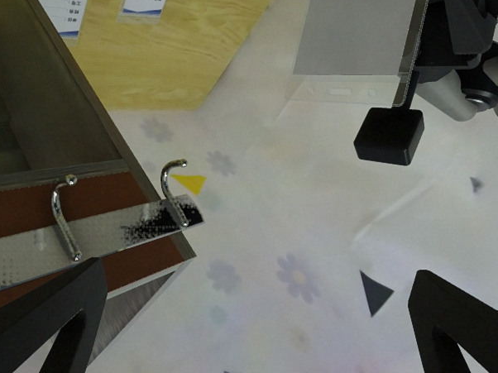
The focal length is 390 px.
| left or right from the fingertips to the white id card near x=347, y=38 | right |
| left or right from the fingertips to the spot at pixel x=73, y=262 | left |
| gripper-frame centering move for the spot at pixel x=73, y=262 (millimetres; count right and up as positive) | (-98, -61) |
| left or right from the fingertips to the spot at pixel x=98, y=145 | left |
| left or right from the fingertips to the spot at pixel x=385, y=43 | right |
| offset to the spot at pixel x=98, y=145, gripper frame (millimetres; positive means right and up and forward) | (-121, -41, 185) |
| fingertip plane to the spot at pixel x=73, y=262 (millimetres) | 73 |
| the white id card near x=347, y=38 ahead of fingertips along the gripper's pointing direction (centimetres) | 16.0 |
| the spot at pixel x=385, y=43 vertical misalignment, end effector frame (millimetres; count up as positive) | 44 |
